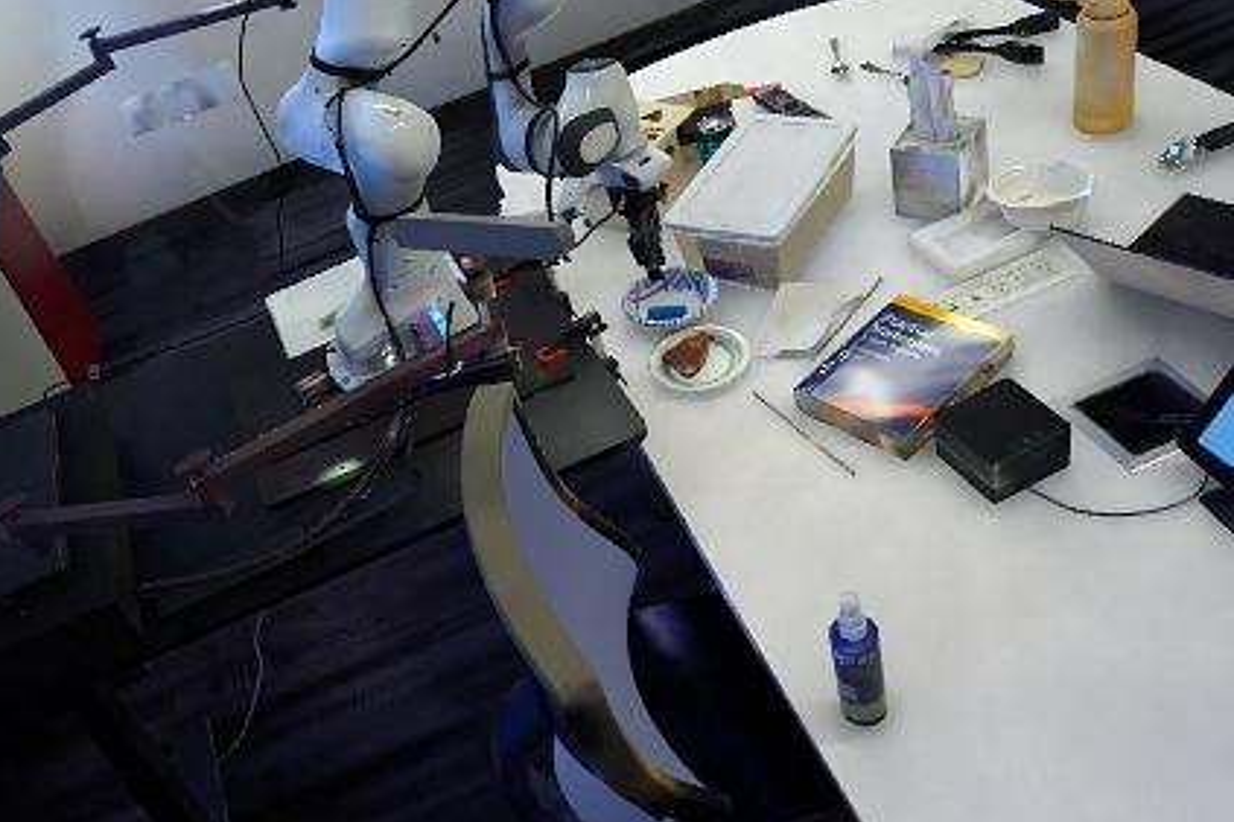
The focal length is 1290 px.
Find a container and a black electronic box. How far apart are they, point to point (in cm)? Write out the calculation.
Container: at (748, 170), depth ≈ 208.5 cm
Black electronic box: at (1019, 435), depth ≈ 158.1 cm
Offset across the image ≈ 46.3 cm
Depth offset = 208.5 − 158.1 = 50.4 cm
Straight-line distance = √(offset across the image² + depth offset²) = √(46.3² + 50.4²) = 68.4 cm
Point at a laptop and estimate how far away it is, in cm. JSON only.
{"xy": [1185, 252], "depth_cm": 182.9}
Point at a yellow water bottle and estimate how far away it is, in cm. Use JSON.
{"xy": [1101, 112], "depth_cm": 208.6}
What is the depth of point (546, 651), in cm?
123.5
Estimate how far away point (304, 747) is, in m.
2.536
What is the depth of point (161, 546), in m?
1.726
